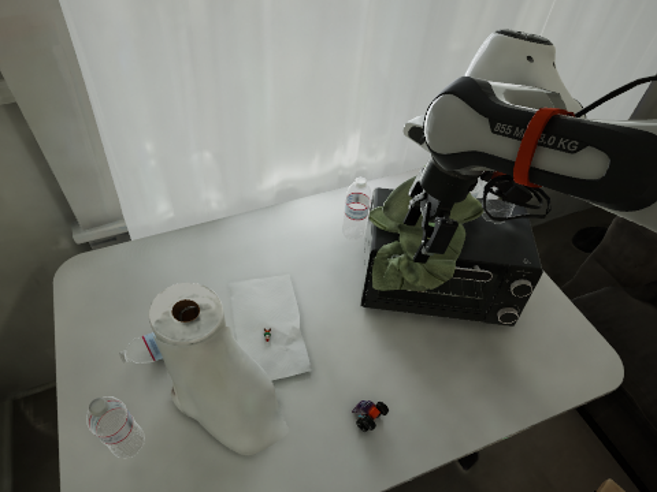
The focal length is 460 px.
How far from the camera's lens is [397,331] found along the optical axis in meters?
1.079

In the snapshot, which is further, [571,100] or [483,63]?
[483,63]

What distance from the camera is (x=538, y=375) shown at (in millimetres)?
1032

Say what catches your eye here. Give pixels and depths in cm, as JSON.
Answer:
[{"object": "water bottle", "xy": [111, 428], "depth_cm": 74.1}, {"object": "white paper towel roll", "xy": [204, 388], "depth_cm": 79.6}, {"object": "purple toy car", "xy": [370, 413], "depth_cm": 88.7}, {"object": "white paper sheet", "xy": [288, 358], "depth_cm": 100.6}]

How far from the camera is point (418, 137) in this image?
2.169 feet

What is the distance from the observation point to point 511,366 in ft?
3.414

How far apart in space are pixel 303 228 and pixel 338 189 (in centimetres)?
19.6

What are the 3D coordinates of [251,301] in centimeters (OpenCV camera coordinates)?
(-19.0, 13.5, 110.3)

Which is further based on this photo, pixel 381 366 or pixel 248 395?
pixel 381 366

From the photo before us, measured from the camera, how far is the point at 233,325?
3.472ft

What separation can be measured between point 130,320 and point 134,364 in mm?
116

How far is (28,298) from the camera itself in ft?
4.340

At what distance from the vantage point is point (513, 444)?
1.669 metres

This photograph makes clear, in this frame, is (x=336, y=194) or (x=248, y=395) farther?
(x=336, y=194)

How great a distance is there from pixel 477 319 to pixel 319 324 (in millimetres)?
365

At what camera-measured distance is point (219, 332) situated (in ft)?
2.434

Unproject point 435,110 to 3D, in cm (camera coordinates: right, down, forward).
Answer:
(11.5, -14.7, 49.9)

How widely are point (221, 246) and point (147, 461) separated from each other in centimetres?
54.7
